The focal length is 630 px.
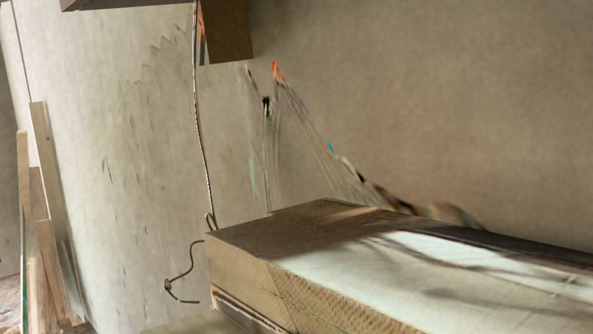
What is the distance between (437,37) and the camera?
0.58 m

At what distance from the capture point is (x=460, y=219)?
60.0cm

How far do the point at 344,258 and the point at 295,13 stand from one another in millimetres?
377

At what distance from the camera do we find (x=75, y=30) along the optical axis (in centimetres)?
198.0

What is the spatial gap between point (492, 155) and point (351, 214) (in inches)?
7.25

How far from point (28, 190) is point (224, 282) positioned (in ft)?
8.37

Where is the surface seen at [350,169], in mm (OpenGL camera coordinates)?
(64, -3, -752)

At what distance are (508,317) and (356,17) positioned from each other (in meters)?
0.40

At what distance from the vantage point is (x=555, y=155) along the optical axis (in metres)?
0.49

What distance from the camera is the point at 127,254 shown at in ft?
6.29

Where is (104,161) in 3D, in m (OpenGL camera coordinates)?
(-0.599, 0.018, -1.962)

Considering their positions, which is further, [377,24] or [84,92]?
[84,92]

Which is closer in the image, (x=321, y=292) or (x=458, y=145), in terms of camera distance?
(x=321, y=292)

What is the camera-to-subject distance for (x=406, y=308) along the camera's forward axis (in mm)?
415

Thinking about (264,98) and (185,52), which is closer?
(264,98)

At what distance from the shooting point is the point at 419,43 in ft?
1.98

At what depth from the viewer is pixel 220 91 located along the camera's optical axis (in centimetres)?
105.4

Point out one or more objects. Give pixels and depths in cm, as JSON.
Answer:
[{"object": "wooden plank", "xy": [570, 270], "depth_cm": 44.2}]
